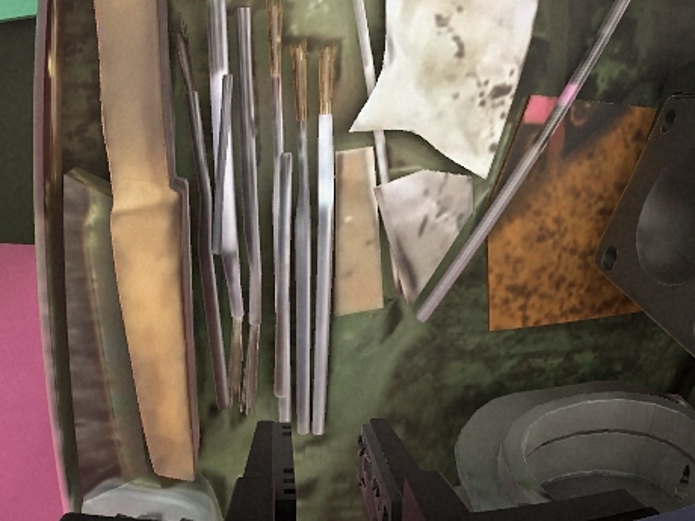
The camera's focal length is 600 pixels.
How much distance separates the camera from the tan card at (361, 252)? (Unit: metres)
around 0.215 metres

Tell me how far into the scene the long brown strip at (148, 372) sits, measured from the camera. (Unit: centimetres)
around 18.9 centimetres

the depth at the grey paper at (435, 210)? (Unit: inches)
around 8.4 inches

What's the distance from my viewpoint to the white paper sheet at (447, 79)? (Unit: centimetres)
around 19.6 centimetres

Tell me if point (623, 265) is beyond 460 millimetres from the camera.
no

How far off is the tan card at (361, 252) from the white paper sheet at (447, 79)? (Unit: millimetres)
around 68 millimetres

